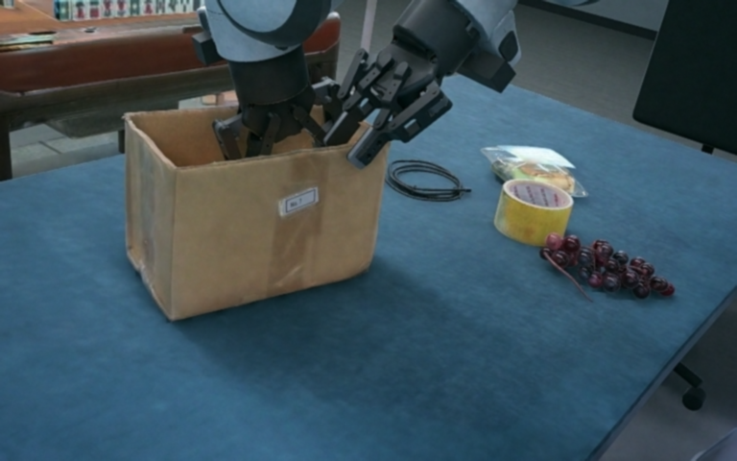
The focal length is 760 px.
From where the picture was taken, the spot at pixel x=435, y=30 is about 70 centimeters away.
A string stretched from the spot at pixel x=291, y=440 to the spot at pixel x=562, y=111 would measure 109 centimeters.
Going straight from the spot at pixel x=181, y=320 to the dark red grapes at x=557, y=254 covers 44 centimeters.
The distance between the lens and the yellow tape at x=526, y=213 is 95 centimeters.
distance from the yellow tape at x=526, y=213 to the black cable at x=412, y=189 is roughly 17 centimeters
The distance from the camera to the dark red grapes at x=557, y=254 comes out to 89 centimeters.
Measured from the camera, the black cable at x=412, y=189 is 104 centimeters away.
